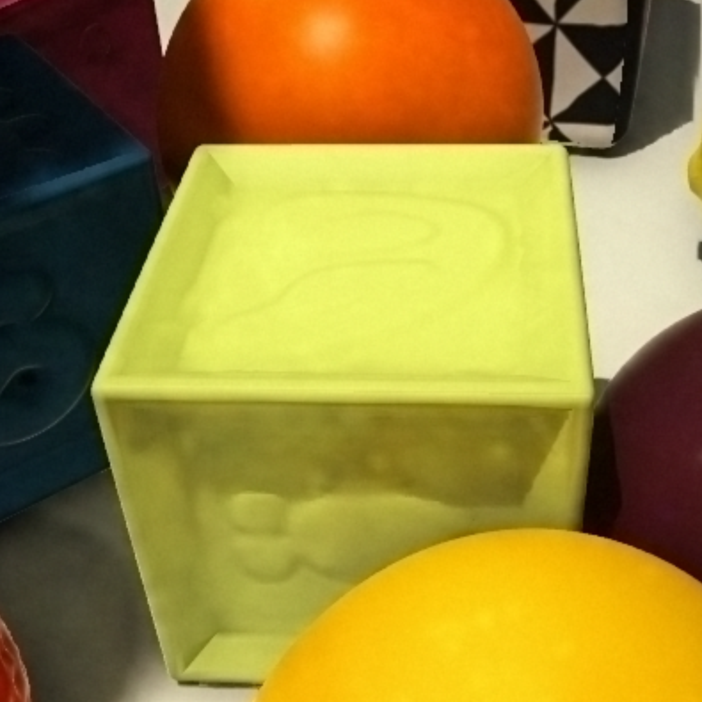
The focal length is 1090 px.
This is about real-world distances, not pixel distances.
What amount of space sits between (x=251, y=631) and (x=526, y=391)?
5.9 cm

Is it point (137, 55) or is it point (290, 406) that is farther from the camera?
point (137, 55)

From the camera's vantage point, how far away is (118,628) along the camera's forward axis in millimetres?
162

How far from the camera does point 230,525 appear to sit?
0.447ft

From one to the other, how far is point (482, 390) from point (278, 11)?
3.36 inches

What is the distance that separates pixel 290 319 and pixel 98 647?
0.201ft

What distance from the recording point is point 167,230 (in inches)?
5.59

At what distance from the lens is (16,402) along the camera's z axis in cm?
17.0

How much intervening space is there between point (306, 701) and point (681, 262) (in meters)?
0.156

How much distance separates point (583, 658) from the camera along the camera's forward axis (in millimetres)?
85

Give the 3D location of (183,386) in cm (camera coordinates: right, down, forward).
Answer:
(-1.8, 0.4, 11.8)

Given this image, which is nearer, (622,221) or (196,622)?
(196,622)

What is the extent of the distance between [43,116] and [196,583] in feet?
0.257

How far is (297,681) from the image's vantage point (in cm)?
9.5

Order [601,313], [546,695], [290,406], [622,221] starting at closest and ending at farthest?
[546,695] < [290,406] < [601,313] < [622,221]

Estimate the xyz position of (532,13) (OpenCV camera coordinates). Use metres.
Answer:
(0.040, -0.074, 0.234)

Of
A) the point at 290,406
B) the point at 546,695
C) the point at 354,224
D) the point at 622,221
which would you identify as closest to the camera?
the point at 546,695

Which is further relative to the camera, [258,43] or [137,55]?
[137,55]

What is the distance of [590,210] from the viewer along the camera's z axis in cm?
23.8

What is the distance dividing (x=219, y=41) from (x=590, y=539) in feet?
0.360

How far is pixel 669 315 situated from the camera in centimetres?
20.9

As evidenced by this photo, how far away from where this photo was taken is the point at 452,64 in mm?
171

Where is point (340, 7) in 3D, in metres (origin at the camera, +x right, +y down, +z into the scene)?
(-0.002, -0.054, 0.169)
